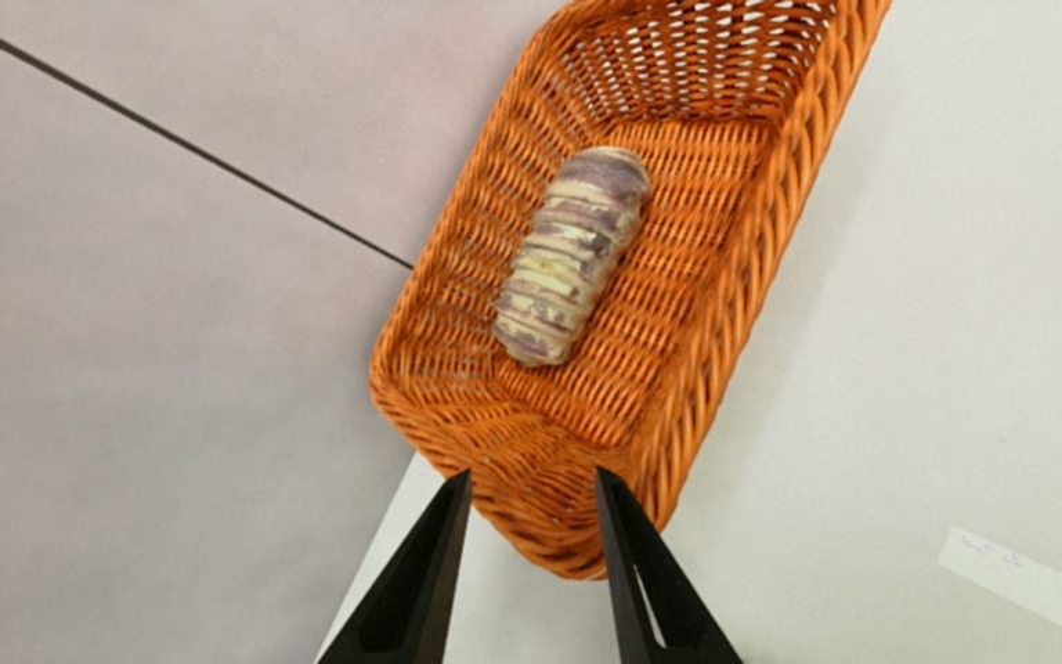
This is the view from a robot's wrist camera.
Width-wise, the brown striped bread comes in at 5.7 centimeters.
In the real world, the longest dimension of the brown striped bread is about 15.0 centimeters.
